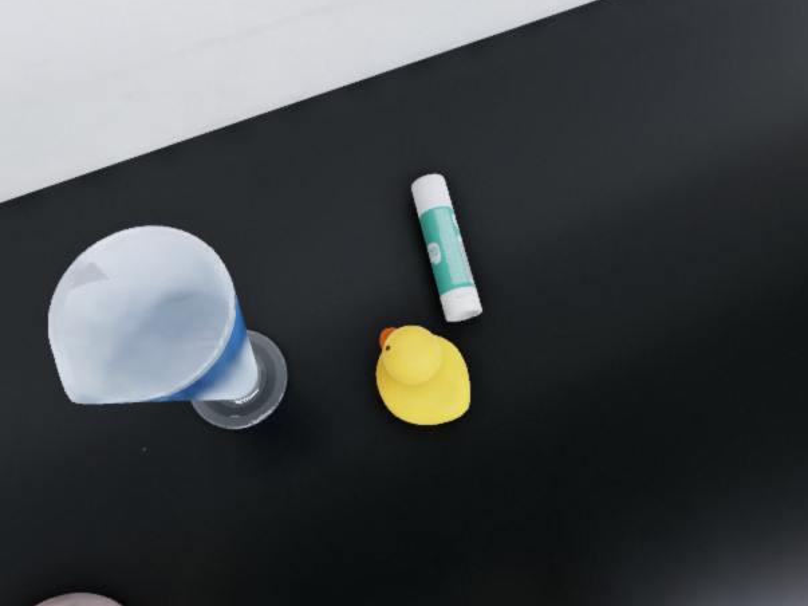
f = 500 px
- check: width of the yellow rubber duck < 1 inch? (yes/no)
- no
- Let me check the distance from the blue cup at (x=196, y=347) to the yellow rubber duck at (x=406, y=358). Measure in inches.
- around 3.8 inches
